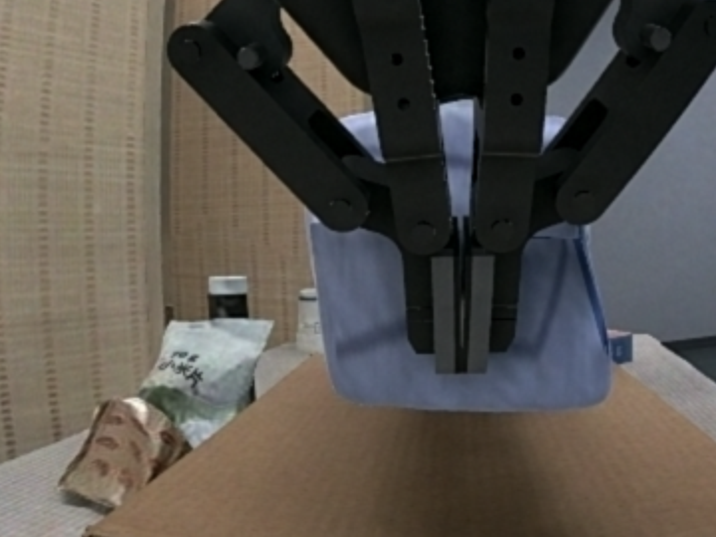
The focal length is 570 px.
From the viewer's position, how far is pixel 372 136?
0.585ft

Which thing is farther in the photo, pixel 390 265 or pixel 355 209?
pixel 390 265

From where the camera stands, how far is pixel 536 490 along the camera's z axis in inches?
8.23

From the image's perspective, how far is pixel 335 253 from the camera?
0.554 ft

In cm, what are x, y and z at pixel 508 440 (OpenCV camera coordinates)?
(7.3, 8.6, 26.9)

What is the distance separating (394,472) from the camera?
24.1 cm

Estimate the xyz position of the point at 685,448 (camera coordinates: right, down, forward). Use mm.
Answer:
(145, 85, 222)

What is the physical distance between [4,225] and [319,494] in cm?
58.0

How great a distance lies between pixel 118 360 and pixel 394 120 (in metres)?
0.735

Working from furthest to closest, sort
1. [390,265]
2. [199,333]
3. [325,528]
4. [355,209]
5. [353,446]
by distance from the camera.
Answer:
[199,333] → [353,446] → [325,528] → [390,265] → [355,209]

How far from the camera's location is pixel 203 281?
126.4 cm

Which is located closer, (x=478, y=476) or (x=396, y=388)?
(x=396, y=388)

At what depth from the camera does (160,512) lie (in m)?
0.198

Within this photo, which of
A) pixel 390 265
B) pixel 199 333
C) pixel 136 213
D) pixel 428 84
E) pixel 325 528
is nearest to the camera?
pixel 428 84

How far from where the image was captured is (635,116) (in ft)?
0.351

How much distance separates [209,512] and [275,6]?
0.178 meters

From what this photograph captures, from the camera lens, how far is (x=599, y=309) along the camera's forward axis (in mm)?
152

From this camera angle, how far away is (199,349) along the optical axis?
0.548 meters

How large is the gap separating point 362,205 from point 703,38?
8.2 cm

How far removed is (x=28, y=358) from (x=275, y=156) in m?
0.660

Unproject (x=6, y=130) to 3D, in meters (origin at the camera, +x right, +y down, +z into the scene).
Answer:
(-0.433, -0.158, 0.599)

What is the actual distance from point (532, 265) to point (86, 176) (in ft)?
2.266

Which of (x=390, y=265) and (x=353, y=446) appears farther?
(x=353, y=446)
